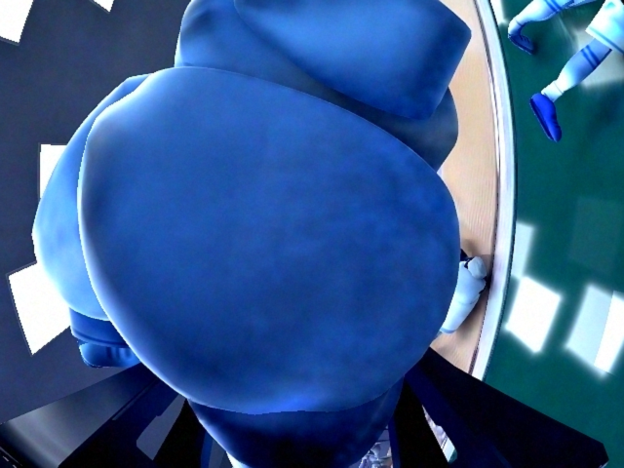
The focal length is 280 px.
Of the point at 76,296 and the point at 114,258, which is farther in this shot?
the point at 76,296

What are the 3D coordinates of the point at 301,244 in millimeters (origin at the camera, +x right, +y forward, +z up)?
(-1, 27, -1)

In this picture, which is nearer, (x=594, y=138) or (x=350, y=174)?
(x=350, y=174)

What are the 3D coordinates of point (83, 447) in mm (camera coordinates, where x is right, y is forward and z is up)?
(-38, 26, -36)

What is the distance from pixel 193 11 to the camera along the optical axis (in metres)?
0.036

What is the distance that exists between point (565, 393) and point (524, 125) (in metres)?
0.473

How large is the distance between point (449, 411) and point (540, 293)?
47.4 centimetres

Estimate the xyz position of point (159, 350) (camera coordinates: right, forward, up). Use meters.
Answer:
(-0.020, 0.030, -0.015)

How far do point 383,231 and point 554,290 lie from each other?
0.484 m

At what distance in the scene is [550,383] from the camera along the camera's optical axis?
0.280 meters

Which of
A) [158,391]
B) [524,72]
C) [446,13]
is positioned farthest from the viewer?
[524,72]

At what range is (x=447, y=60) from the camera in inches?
1.23

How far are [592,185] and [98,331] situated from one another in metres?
0.530

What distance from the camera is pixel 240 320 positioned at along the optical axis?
2.7 centimetres

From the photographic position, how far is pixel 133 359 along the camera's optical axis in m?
0.216

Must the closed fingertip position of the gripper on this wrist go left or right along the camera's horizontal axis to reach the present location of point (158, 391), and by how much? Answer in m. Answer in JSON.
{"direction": "left", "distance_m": 0.031}

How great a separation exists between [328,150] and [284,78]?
1.5 cm

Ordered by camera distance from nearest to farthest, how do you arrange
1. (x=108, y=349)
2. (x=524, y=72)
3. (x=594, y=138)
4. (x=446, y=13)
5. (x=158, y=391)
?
(x=446, y=13) < (x=158, y=391) < (x=108, y=349) < (x=594, y=138) < (x=524, y=72)

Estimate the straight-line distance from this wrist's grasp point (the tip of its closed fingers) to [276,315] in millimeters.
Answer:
74

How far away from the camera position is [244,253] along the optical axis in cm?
2.7

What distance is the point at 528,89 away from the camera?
36.9 centimetres

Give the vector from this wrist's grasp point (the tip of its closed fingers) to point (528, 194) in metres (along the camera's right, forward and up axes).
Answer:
(0.399, 0.304, 0.109)

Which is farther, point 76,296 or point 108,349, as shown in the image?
point 108,349

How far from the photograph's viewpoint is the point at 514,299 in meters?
0.419

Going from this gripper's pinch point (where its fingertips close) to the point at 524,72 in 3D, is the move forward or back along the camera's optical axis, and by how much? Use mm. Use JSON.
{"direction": "forward", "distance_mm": 277}

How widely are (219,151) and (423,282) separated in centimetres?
3.0

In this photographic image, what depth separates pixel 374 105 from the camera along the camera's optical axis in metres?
0.037
